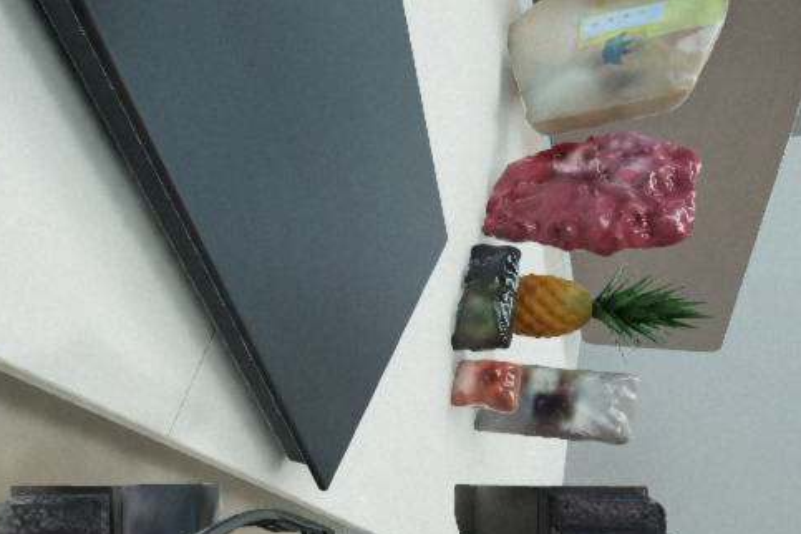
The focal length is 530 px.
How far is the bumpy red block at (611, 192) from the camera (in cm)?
54.6
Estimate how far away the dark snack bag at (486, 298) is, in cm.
53.0
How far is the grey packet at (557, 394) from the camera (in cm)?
62.2
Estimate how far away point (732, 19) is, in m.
0.653
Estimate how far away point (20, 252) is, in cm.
16.9
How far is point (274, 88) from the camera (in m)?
0.225
